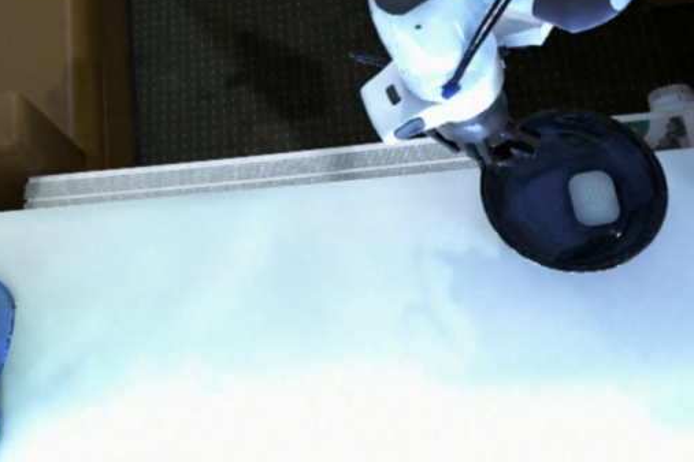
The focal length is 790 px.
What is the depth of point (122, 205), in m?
1.040
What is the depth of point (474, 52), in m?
0.632
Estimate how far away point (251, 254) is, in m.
0.984
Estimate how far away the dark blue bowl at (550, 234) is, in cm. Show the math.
True span ~ 18.9 cm
Edges: (523, 258), (628, 126)
Apparent span = sqrt((628 - 523)**2 + (258 - 126)**2) = 169 px
Distance = focal length * true span / apparent span = 790 * 18.9 / 169 = 88.3 cm
